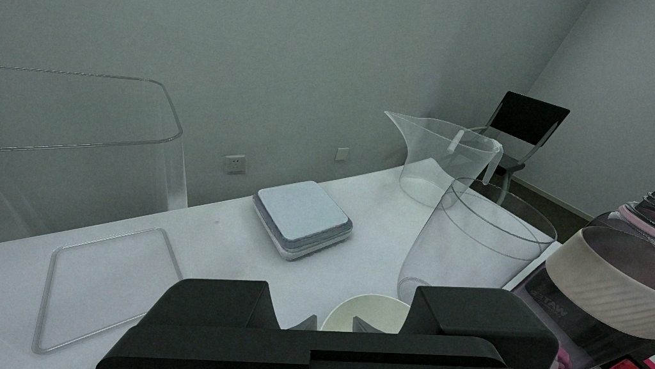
Depth reading at the point at (446,61) (m)? Answer in a sentence.
The scene depth at the point at (446,61) is 1.552 m.
The translucent plastic pitcher near (428,162) is how far from the camera (m)? Answer in a sentence.
The depth of the translucent plastic pitcher near (428,162) is 0.431 m.
From the camera, how far is the point at (338,157) (m)? Answer in a sentence.
From the lens, the point at (338,157) is about 1.499 m away.
If I'm looking through this camera, how far away is the point at (240,252) (m)? Answer in a sentence.
Seen from the camera, the point at (240,252) lies at a depth of 0.280 m.
Compute the depth of the point at (424,14) in camera coordinates. In m, please. Answer in a sentence.
The photo places the point at (424,14) at a depth of 1.237 m.
Distance between the translucent plastic pitcher near (428,162) and the point at (338,157) please
In m, please. Answer in a sentence.
The segment joining the translucent plastic pitcher near (428,162) and the point at (338,157) has a length of 1.083 m.
